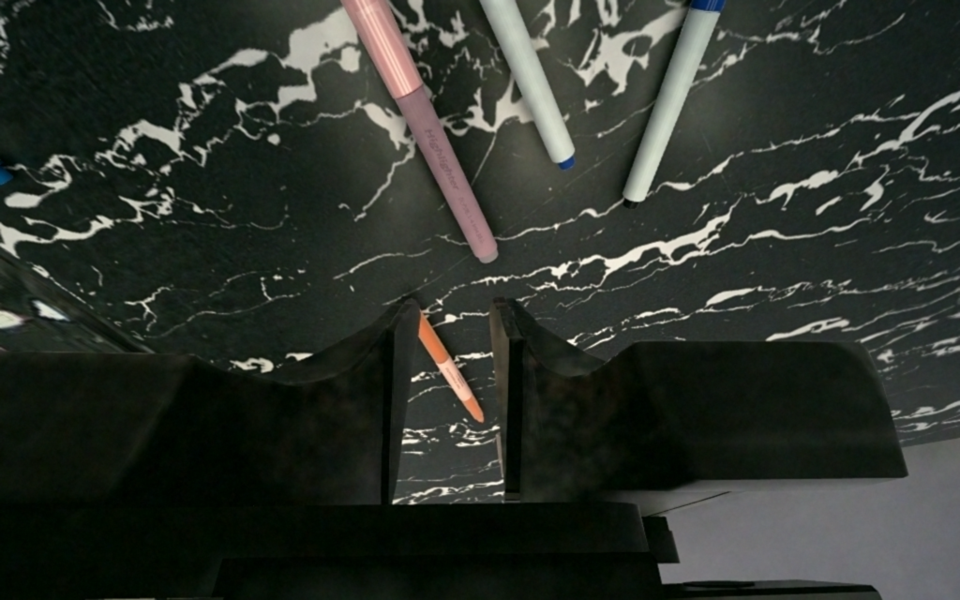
Q: How far does the orange pen at <450, 366> sit to either side of the jaws? Roughly is fine. Don't use digits.
A: One centimetre left.
Q: Give the along-axis distance from the fingertip plane to the white marker at <682, 83>. Roughly is fine. Don't use digits.
A: Six centimetres.
Q: How far to the left or right of where the gripper is pointing is the white marker at <682, 83>? Roughly is fine. Don't use digits.
A: Eight centimetres right.
Q: So is the point at <566, 13> left of the fingers, or right of them?
A: Right.
Q: left or right of the gripper, the pink cap at <406, 80>?
A: Left.
